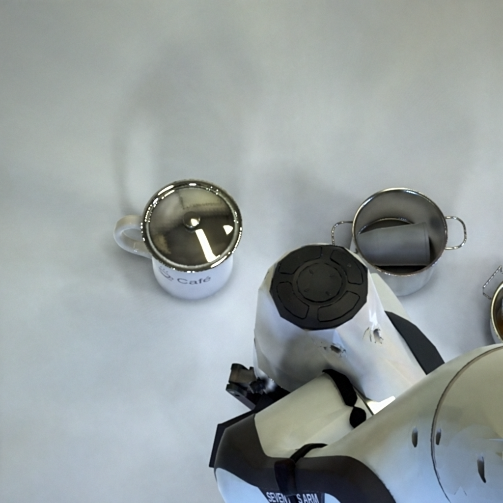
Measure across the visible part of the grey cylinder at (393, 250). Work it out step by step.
Physical size ≈ 3.9 cm
Endpoints: (390, 226), (396, 265)
Size in the image = √((396 − 390)² + (265 − 226)²) = 39 px
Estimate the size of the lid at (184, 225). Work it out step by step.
Physical size ≈ 9.8 cm
Endpoints: (140, 225), (242, 225)
Size in the image = 242 − 140 = 102 px
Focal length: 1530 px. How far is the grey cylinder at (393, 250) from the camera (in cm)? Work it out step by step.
Distance = focal length × physical size ÷ size in the image = 1530 × 3.9 ÷ 39 = 153.0 cm
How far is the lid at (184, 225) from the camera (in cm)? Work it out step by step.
Distance = focal length × physical size ÷ size in the image = 1530 × 9.8 ÷ 102 = 147.0 cm
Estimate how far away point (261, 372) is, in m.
1.196
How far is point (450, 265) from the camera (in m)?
1.566
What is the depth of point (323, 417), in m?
1.068
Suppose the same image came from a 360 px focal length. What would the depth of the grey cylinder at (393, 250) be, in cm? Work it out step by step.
Distance = focal length × physical size ÷ size in the image = 360 × 3.9 ÷ 39 = 36.0 cm
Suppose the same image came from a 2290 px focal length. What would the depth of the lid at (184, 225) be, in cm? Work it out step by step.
Distance = focal length × physical size ÷ size in the image = 2290 × 9.8 ÷ 102 = 220.0 cm
